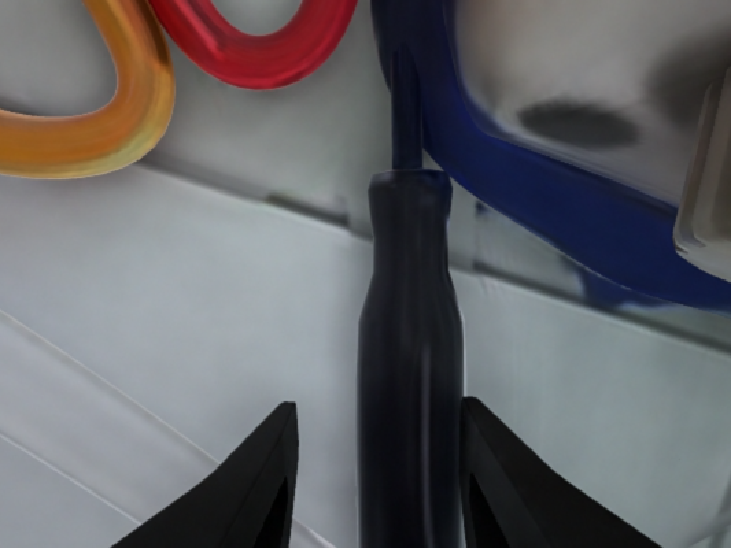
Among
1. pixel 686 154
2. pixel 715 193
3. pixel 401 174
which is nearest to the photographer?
pixel 715 193

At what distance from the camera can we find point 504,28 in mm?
81

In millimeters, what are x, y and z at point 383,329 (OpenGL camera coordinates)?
(4, -11, -108)

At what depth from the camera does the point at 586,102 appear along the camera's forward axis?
0.08 meters

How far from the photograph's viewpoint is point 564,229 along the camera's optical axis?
125mm

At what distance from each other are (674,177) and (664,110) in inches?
1.25

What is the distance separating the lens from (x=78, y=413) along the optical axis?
0.339 ft

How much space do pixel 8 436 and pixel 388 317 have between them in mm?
74

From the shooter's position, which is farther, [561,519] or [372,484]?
[372,484]

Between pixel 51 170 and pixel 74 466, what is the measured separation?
0.183 ft

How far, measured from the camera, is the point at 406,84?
0.355ft

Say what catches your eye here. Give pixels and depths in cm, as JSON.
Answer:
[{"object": "black handled screwdriver", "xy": [410, 487], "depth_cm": 10.7}]

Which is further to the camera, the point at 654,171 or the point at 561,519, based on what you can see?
the point at 654,171

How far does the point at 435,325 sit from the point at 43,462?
0.08m

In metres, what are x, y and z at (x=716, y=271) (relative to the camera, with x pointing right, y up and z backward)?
(0.045, 0.000, -0.070)

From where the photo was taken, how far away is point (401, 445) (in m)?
0.11

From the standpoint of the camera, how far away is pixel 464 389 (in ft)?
0.38

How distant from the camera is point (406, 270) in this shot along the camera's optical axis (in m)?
0.11
